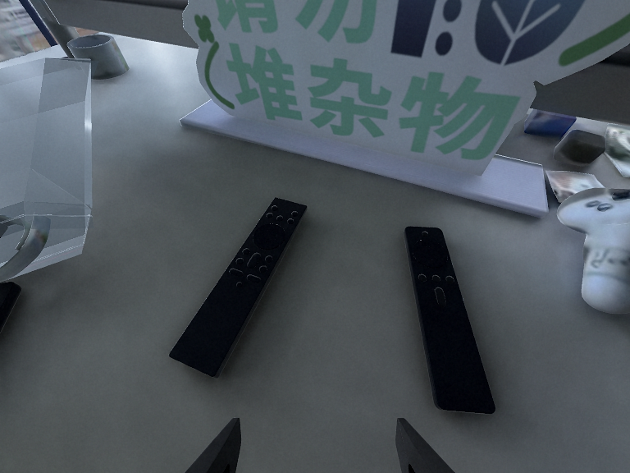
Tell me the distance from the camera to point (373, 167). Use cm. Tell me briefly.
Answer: About 31.4 centimetres from the camera.
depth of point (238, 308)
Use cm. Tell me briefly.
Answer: Depth: 19.5 centimetres.
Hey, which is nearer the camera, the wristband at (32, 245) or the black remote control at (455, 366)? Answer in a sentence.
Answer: I'd say the black remote control.
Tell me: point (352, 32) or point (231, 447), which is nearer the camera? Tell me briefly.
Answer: Point (231, 447), it seems.
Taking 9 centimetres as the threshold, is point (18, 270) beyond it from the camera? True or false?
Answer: true
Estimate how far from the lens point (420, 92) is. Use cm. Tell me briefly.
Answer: Roughly 25.9 centimetres from the viewpoint.
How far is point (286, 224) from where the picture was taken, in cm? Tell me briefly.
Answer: Estimated at 24.7 centimetres.
